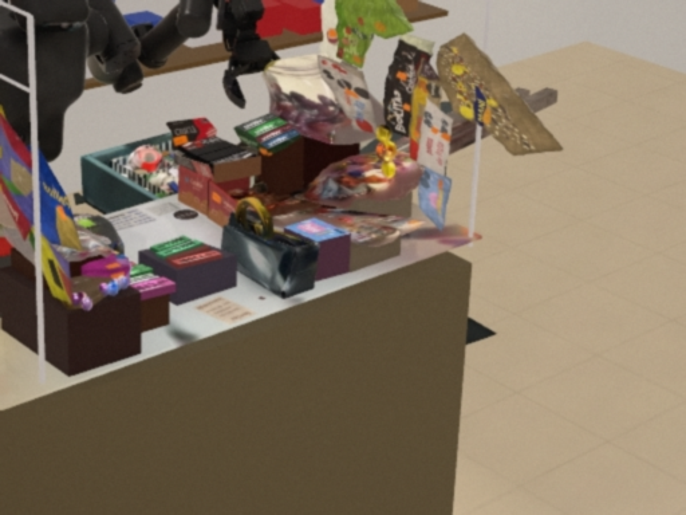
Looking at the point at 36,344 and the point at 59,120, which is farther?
the point at 59,120

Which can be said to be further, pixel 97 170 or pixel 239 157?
pixel 97 170

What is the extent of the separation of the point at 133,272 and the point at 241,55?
0.848m

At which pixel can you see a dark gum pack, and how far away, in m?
[232,152], 3.436 m

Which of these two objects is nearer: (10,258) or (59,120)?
(10,258)

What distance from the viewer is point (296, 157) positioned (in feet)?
11.129

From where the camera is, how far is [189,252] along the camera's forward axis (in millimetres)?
3127

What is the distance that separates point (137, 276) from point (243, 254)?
25.2cm

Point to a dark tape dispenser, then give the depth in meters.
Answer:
[292, 266], 3.110 meters

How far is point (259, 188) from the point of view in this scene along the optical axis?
3.406 m

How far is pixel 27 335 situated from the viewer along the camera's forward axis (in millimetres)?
2933

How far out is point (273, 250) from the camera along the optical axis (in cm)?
313.3

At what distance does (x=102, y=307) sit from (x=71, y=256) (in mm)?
115

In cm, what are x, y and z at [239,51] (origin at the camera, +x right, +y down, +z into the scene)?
(-22.5, -44.6, 371.6)

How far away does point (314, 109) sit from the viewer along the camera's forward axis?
343.8 centimetres

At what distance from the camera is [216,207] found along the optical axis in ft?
11.091

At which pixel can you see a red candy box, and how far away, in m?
(188, 180), 3.441 m

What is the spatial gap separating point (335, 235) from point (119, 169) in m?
0.777

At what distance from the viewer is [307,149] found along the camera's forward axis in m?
3.452

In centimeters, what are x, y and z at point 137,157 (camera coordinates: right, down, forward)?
(-45.2, -21.9, 376.9)

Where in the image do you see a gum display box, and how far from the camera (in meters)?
(271, 141), 3.349 meters
